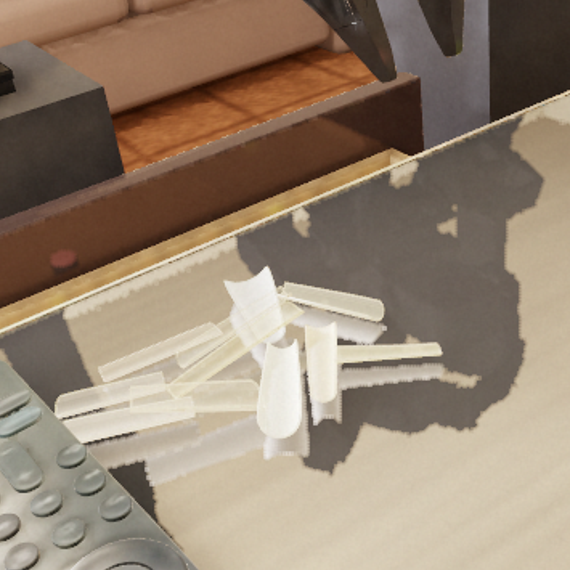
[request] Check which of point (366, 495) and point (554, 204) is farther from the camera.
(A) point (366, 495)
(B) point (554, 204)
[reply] (B)
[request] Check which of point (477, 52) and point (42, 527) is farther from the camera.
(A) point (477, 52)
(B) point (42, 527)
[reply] (A)
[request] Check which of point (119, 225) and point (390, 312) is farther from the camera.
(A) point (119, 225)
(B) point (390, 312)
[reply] (A)
